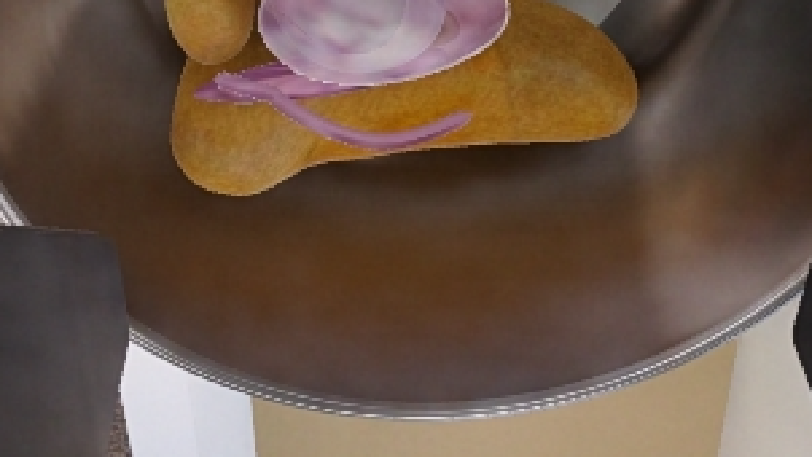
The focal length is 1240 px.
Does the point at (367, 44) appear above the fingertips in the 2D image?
Yes.
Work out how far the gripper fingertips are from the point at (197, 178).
About 57 mm from the point at (197, 178).
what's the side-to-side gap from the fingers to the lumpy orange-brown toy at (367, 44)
My estimate is 8 mm to the left.
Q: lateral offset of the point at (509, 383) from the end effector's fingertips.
Estimate: 12 mm to the right.
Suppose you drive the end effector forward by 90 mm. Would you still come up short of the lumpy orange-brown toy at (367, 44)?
No
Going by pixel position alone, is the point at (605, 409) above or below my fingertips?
The point at (605, 409) appears below the fingertips in the picture.
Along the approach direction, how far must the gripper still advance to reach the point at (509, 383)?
Around 42 mm forward.
